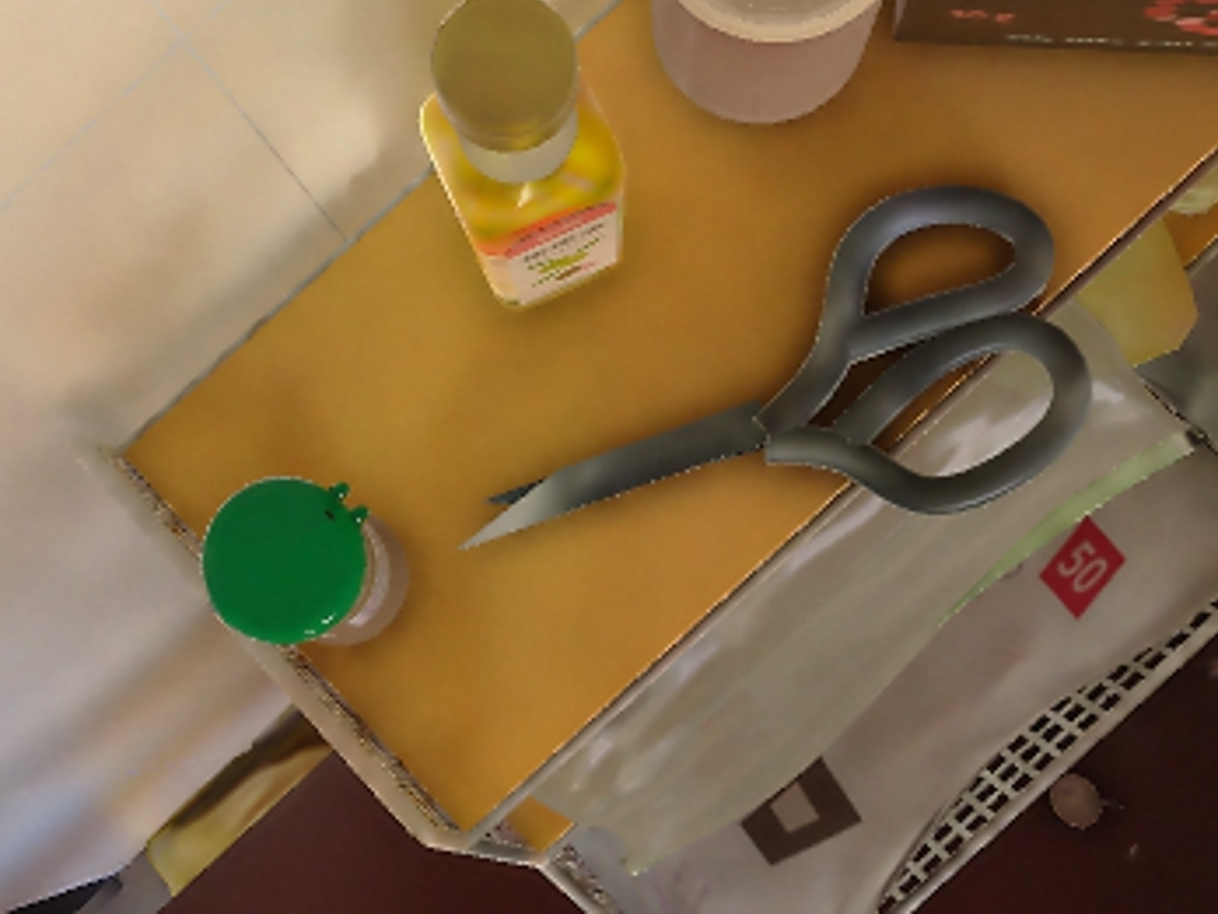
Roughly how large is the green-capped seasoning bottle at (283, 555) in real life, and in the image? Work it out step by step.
True size: about 4.1 cm
Edges: (279, 644), (288, 476)
Apparent size = sqrt((288 - 279)^2 + (644 - 476)^2) = 168 px
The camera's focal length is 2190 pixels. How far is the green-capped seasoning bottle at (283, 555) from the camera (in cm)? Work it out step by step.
Depth = focal length * true size / apparent size = 2190 * 4.1 / 168 = 53.4 cm
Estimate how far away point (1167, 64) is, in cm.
64.3
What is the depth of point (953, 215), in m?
0.63
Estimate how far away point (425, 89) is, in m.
0.65
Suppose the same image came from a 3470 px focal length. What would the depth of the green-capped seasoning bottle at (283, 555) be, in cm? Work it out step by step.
Depth = focal length * true size / apparent size = 3470 * 4.1 / 168 = 84.7 cm
